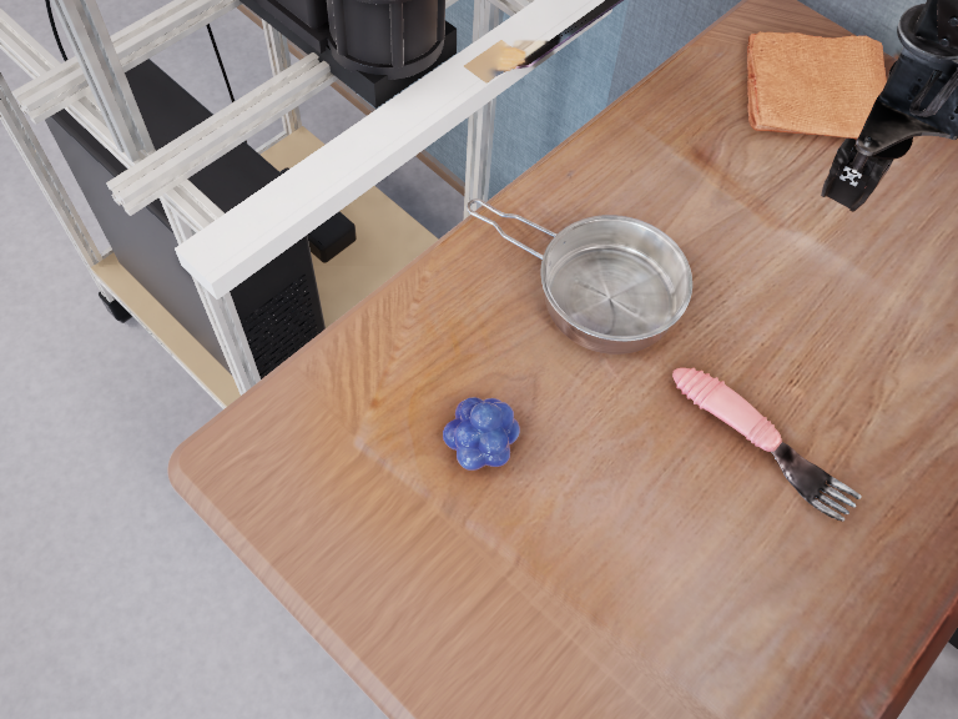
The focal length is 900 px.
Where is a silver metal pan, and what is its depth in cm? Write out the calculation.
Location: (616, 293)
Endpoints: (568, 338), (583, 218)
Size in the image = sqrt((583 - 568)^2 + (338 - 218)^2) = 121 px
True size ≈ 8.4 cm
Distance from the camera = focal length * true size / size in the image = 900 * 8.4 / 121 = 62.5 cm
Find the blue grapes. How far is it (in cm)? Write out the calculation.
Location: (487, 436)
Endpoints: (464, 467), (498, 399)
Size in the image = sqrt((498 - 464)^2 + (467 - 399)^2) = 76 px
True size ≈ 4.8 cm
Distance from the camera = focal length * true size / size in the image = 900 * 4.8 / 76 = 56.8 cm
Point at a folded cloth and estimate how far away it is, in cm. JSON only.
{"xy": [850, 84], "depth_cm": 71.5}
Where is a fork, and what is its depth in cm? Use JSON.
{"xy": [754, 431], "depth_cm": 55.4}
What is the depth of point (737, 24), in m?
0.76
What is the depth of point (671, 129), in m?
0.70
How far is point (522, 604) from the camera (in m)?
0.51
